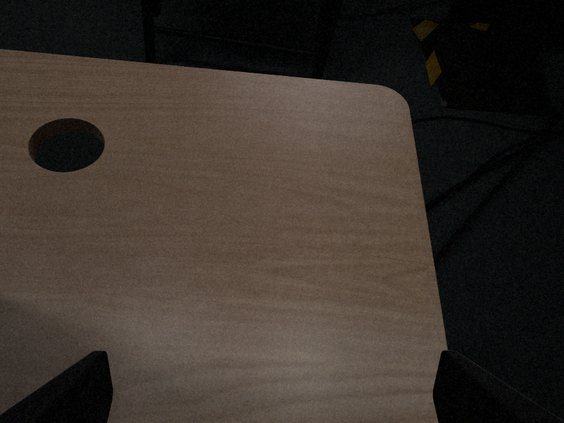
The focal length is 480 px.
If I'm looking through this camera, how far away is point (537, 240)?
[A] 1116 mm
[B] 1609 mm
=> A
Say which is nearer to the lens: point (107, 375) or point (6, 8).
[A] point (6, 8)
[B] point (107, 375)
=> B
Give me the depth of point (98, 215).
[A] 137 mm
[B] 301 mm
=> B
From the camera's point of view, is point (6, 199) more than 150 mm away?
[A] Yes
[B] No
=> A
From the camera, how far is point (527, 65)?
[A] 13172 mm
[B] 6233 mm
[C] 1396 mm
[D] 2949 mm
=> C
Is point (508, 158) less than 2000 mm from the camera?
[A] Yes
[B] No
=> A
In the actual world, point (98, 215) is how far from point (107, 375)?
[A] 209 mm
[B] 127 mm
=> A
